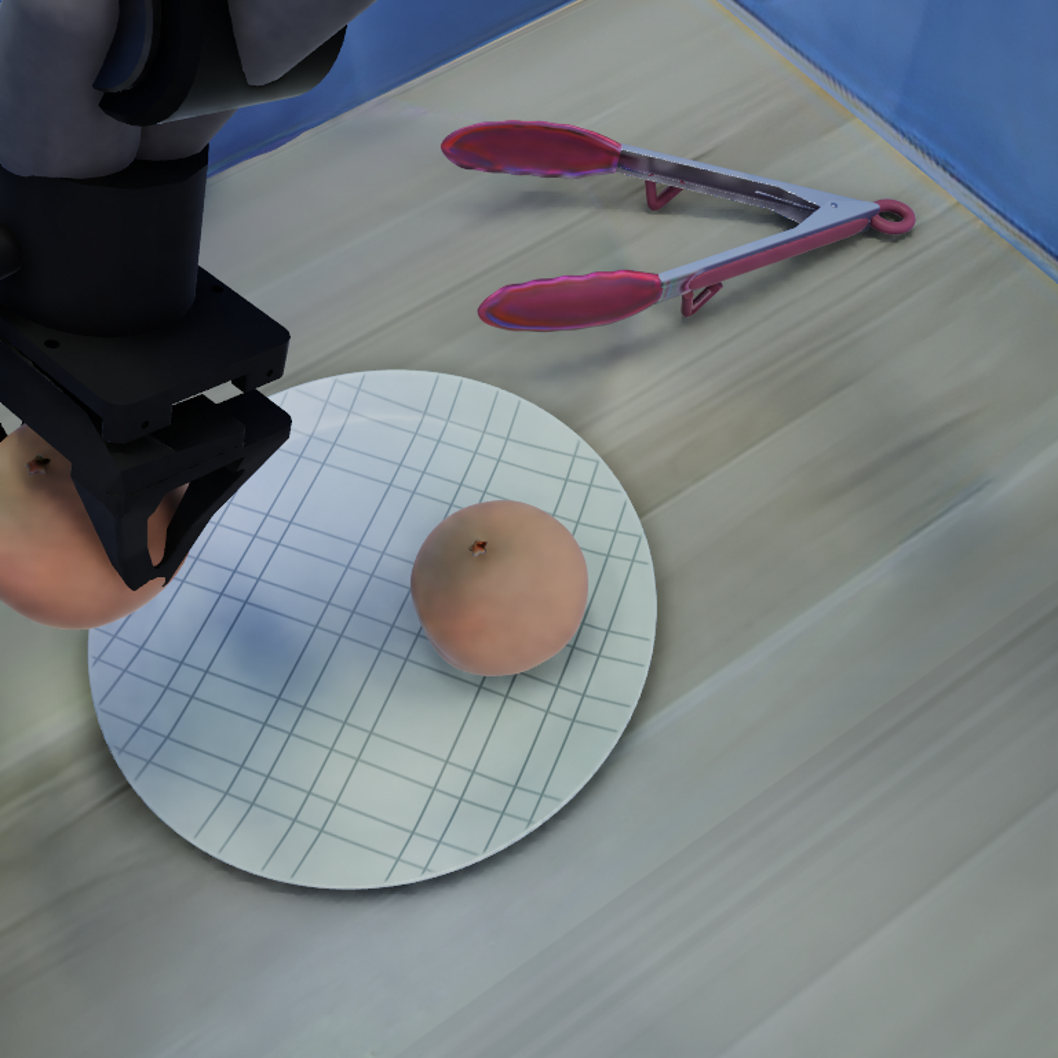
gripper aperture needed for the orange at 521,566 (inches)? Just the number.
2.9
